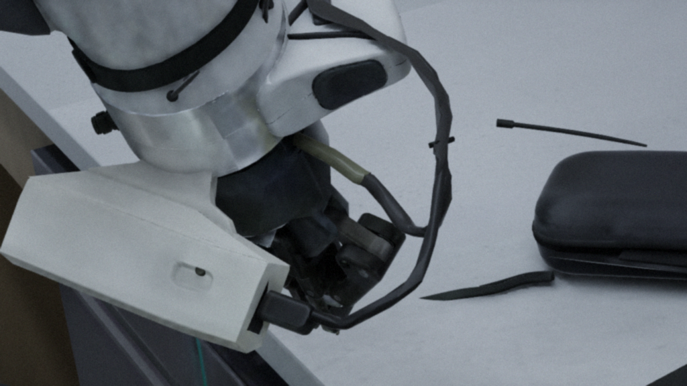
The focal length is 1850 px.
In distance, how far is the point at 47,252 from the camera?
0.795 meters

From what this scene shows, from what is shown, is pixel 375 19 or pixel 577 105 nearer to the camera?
pixel 375 19

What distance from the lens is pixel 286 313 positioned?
74.3 centimetres

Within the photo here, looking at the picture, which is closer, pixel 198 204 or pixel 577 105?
pixel 198 204

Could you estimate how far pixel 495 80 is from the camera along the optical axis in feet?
4.859

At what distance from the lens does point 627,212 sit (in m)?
1.128

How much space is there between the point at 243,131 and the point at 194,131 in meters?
0.021

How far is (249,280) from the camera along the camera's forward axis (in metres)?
0.745

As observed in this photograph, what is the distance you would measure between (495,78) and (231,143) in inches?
29.12

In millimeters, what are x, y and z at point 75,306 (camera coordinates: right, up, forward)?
(-236, -100, 1633)

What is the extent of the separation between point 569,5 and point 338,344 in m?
0.596

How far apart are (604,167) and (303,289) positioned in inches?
13.25

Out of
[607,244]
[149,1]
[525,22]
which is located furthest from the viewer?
[525,22]

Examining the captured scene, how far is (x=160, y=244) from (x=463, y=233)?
49.5 cm

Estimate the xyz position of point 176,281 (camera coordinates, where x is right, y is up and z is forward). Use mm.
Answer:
(-69, -37, 764)

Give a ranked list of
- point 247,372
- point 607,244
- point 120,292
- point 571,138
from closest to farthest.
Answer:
point 120,292
point 607,244
point 247,372
point 571,138

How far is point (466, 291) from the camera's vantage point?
45.58 inches

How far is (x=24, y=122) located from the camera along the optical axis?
1728 mm

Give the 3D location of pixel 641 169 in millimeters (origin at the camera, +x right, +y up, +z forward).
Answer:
(188, 15, 1173)

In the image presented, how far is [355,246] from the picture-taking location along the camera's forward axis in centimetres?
85.4

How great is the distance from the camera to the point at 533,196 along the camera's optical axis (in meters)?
1.280

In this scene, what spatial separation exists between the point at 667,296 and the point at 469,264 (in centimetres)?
13.6

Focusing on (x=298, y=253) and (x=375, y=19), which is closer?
(x=375, y=19)
